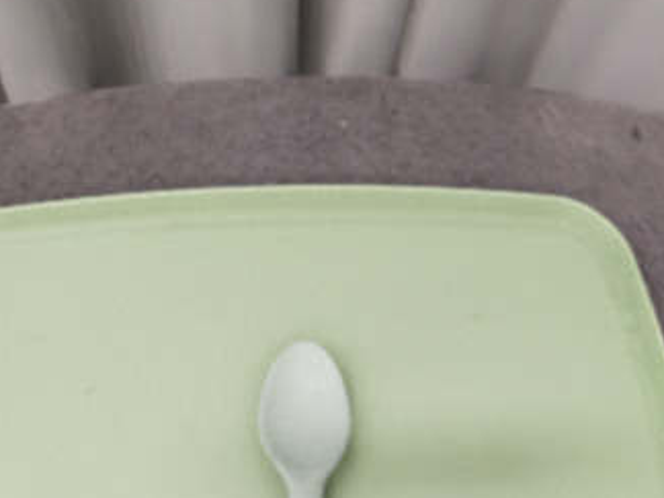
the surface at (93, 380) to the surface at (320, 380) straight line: 3.5 inches
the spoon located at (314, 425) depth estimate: 7.8 inches
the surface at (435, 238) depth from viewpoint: 10.3 inches
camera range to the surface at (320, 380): 8.1 inches
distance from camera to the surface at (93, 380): 8.2 inches
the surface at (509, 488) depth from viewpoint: 7.5 inches
